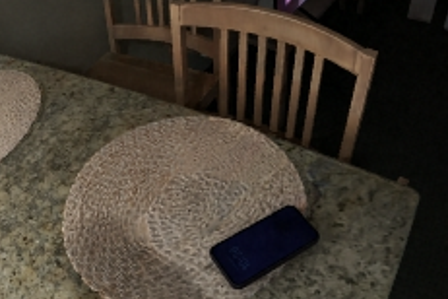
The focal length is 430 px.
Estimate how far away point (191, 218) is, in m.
0.620
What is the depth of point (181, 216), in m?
0.622
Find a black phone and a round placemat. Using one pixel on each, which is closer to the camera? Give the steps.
Black phone: pixel (274, 233), depth ≈ 59.1 cm
Round placemat: pixel (227, 167), depth ≈ 67.8 cm
Comparison: 59.1 < 67.8
Closer to the camera: black phone
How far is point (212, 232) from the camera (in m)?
0.607
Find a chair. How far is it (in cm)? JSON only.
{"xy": [142, 76], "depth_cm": 132.7}
